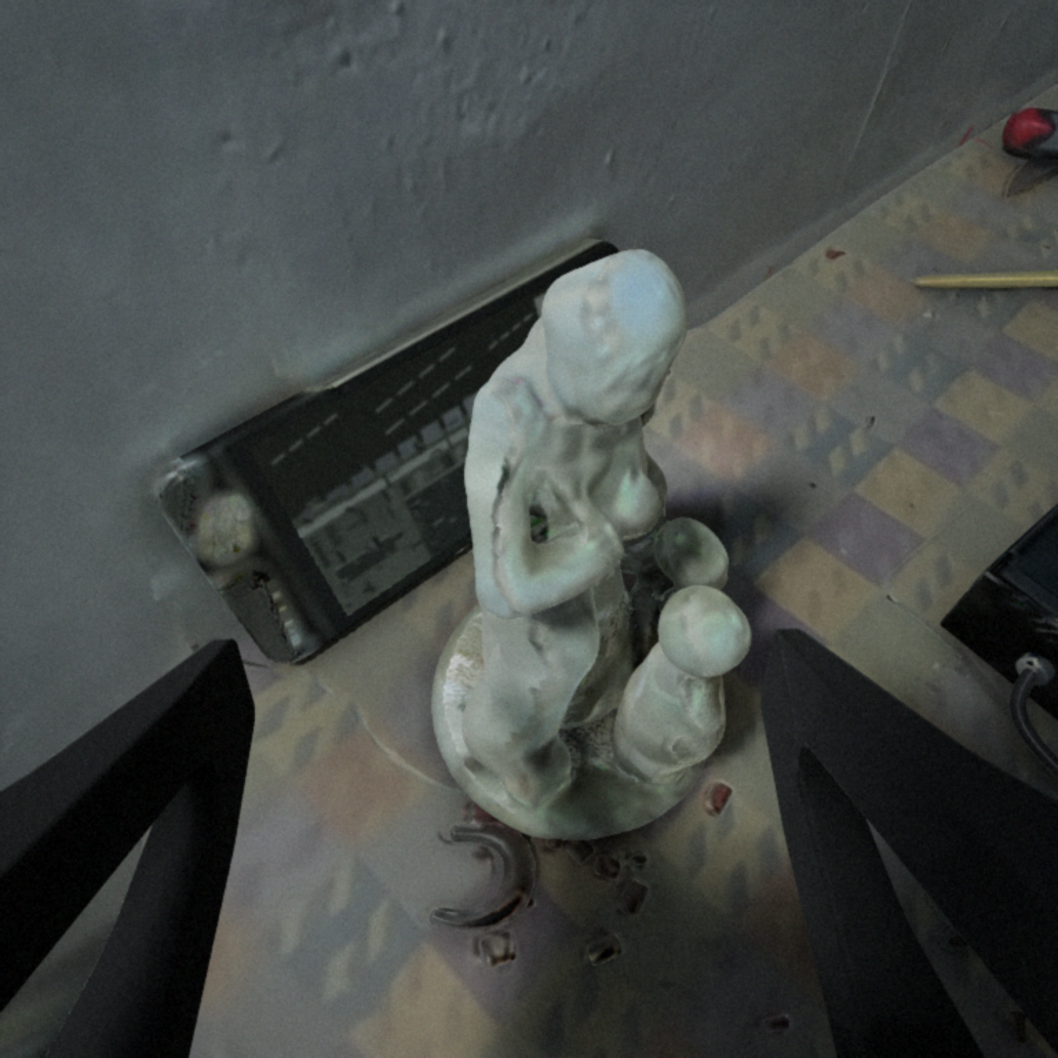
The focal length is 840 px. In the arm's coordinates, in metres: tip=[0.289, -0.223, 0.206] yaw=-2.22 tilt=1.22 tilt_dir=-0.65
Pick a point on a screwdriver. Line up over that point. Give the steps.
Screwdriver: at (1036, 139)
Going straight down, the gripper lands at: (517, 878)
Offset right in the picture ≈ 0.246 m
Offset up in the picture ≈ 0.314 m
Picture right, in the arm's axes = (cos(yaw), sin(yaw)) = (cos(-2.22), sin(-2.22)) = (-0.605, -0.797)
Picture up, in the arm's axes = (-sin(yaw), cos(yaw)) = (0.797, -0.605)
Move = offset right × picture right + offset up × picture up = 0.246 × (-0.605, -0.797) + 0.314 × (0.797, -0.605) = (0.101, -0.386) m
Target = tip + move = (0.289, -0.223) + (0.101, -0.386) = (0.390, -0.609) m
Distance to move = √(0.101² + (-0.386)²) = 0.399 m
Lined up before the move (within 0.02 m)? 0.399 ≥ 0.02, so no
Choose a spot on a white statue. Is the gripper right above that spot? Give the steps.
White statue: at (548, 722)
Going straight down, the gripper lands at: (517, 878)
Offset right in the picture ≈ 0.008 m
Offset up in the picture ≈ 0.026 m
Picture right, in the arm's axes = (cos(yaw), sin(yaw)) = (cos(-2.22), sin(-2.22)) = (-0.605, -0.797)
Picture up, in the arm's axes = (-sin(yaw), cos(yaw)) = (0.797, -0.605)
Move = offset right × picture right + offset up × picture up = 0.008 × (-0.605, -0.797) + 0.026 × (0.797, -0.605) = (0.016, -0.022) m
Target = tip + move = (0.289, -0.223) + (0.016, -0.022) = (0.305, -0.245) m
Distance to move = √(0.016² + (-0.022)²) = 0.027 m
Lined up (within 0.02 m)? 0.027 ≥ 0.02, so no
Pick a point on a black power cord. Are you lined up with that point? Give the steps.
Black power cord: at (1027, 679)
Going straight down, the gripper lands at: (517, 878)
Offset right in the picture ≈ 0.143 m
Offset up in the picture ≈ 0.045 m
Picture right, in the arm's axes = (cos(yaw), sin(yaw)) = (cos(-2.22), sin(-2.22)) = (-0.605, -0.797)
Picture up, in the arm's axes = (-sin(yaw), cos(yaw)) = (0.797, -0.605)
Move = offset right × picture right + offset up × picture up = 0.143 × (-0.605, -0.797) + 0.045 × (0.797, -0.605) = (-0.051, -0.141) m
Target = tip + move = (0.289, -0.223) + (-0.051, -0.141) = (0.238, -0.364) m
Distance to move = √((-0.051)² + (-0.141)²) = 0.150 m
Lined up (within 0.02 m)? 0.150 ≥ 0.02, so no
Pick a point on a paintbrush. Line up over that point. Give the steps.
Paintbrush: at (1043, 280)
Going straight down, the gripper lands at: (517, 878)
Offset right in the picture ≈ 0.221 m
Offset up in the picture ≈ 0.225 m
Picture right, in the arm's axes = (cos(yaw), sin(yaw)) = (cos(-2.22), sin(-2.22)) = (-0.605, -0.797)
Picture up, in the arm's axes = (-sin(yaw), cos(yaw)) = (0.797, -0.605)
Move = offset right × picture right + offset up × picture up = 0.221 × (-0.605, -0.797) + 0.225 × (0.797, -0.605) = (0.046, -0.312) m
Target = tip + move = (0.289, -0.223) + (0.046, -0.312) = (0.335, -0.535) m
Distance to move = √(0.046² + (-0.312)²) = 0.315 m
Lined up before the move (within 0.02 m)? 0.315 ≥ 0.02, so no
